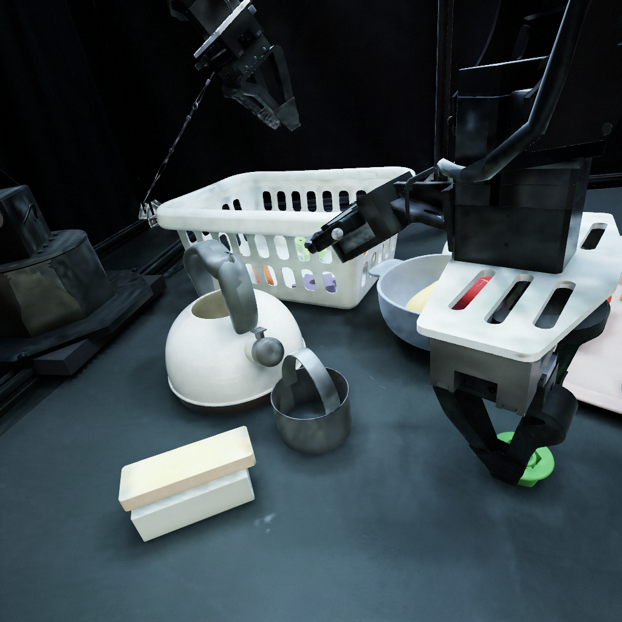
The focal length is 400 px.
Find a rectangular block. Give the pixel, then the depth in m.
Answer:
(166, 514), 0.228 m

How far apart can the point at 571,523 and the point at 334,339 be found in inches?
8.98

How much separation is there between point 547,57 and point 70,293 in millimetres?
439

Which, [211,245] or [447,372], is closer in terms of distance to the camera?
[447,372]

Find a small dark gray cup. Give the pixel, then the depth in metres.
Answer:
(289, 430), 0.266 metres

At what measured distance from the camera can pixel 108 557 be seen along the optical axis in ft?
0.748

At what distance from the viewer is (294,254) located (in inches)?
16.26

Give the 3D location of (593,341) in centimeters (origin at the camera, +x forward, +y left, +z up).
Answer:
(33.1, -23.5, -2.5)

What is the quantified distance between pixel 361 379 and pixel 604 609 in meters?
0.194

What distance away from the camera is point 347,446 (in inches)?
10.79

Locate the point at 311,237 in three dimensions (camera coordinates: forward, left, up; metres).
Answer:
(0.247, -0.001, 0.046)

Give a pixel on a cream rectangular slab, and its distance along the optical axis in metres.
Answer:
(201,455), 0.240 metres

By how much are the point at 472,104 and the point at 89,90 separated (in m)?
0.797

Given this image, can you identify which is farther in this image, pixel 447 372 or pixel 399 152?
pixel 399 152

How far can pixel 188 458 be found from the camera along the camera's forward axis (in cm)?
23.9

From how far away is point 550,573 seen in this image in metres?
0.192

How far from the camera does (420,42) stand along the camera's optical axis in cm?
63.3

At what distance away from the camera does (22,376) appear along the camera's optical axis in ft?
1.224

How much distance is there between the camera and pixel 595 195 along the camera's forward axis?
0.644 meters

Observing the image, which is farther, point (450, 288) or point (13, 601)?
point (13, 601)

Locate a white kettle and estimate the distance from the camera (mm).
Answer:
(224, 372), 299 mm
